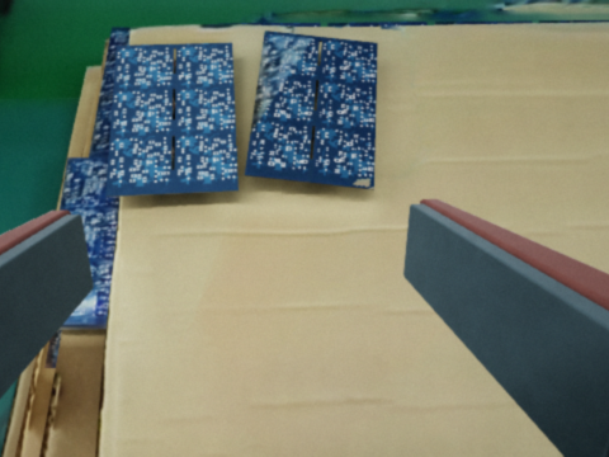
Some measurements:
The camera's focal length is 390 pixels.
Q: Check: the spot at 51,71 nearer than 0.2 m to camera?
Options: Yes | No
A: No
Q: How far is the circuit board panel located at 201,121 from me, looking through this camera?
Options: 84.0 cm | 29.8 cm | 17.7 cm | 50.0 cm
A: 29.8 cm
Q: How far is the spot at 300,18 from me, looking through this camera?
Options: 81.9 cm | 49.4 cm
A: 49.4 cm
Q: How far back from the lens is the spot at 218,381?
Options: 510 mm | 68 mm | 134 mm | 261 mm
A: 261 mm
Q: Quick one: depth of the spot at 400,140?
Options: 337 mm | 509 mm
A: 337 mm
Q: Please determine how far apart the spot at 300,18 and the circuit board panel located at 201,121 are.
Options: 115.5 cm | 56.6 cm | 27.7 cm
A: 27.7 cm
